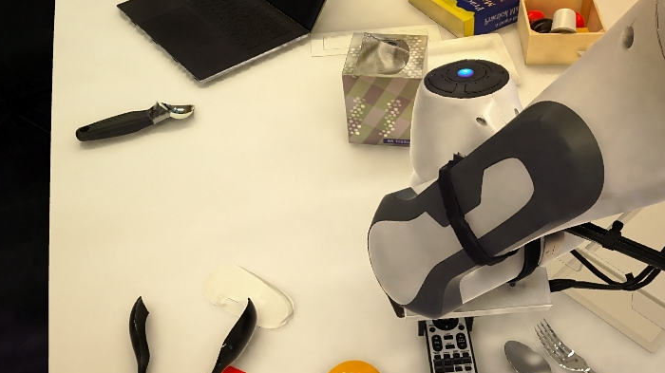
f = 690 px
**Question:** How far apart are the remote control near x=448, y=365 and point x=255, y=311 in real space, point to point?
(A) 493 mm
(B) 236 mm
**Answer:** (B)

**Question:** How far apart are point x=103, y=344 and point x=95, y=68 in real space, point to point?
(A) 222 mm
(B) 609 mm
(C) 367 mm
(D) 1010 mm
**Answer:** (B)

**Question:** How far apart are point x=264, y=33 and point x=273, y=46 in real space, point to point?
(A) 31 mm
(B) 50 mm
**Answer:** (B)

